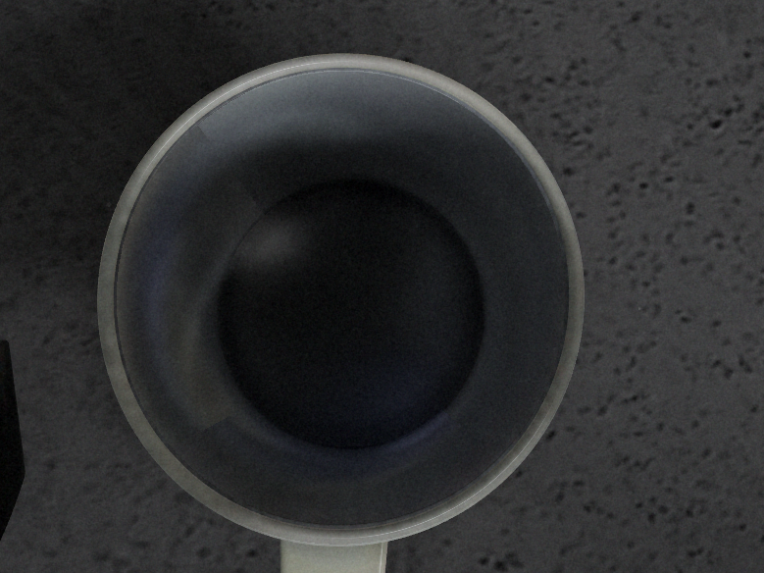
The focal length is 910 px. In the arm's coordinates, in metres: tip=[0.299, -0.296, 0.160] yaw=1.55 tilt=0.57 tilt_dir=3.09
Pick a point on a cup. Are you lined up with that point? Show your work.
Cup: at (296, 381)
Where the gripper would land: (383, 379)
Gap right in the image: about -0.023 m
Gap up in the image: about 0.000 m
Image right, in the arm's axes = (cos(yaw), sin(yaw)) = (cos(1.55), sin(1.55)) = (0.021, 1.000)
Image up, in the arm's axes = (-sin(yaw), cos(yaw)) = (-1.000, 0.021)
Move = gap right * image right + gap up * image up = -0.023 * (0.021, 1.000) + 0.000 * (-1.000, 0.021) = (0.000, -0.023) m
Goal = tip + move = (0.299, -0.296) + (0.000, -0.023) = (0.299, -0.319) m
Length of the move = sqrt(0.000^2 + (-0.023)^2) = 0.023 m
Lined up (within 0.02 m)? 0.023 >= 0.02, so no
